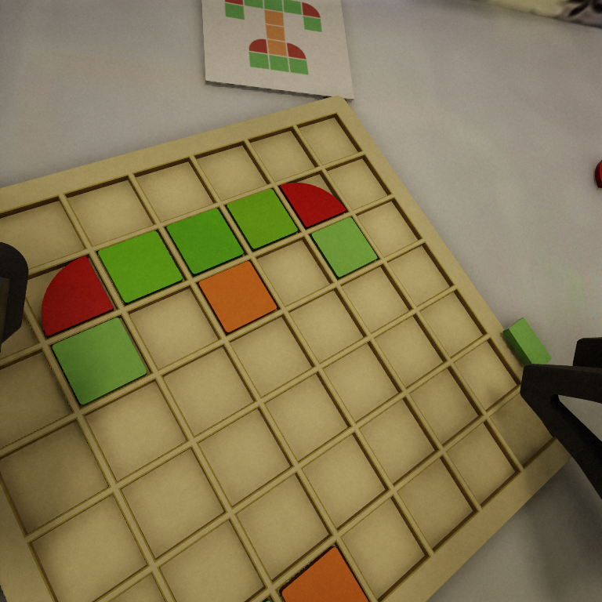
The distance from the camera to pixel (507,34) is 349 millimeters.
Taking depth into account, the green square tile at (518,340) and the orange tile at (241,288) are 136 millimeters apart.
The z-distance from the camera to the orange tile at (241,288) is 200 millimeters.
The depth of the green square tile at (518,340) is 229 millimeters.
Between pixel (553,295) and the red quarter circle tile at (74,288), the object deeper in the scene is pixel (553,295).
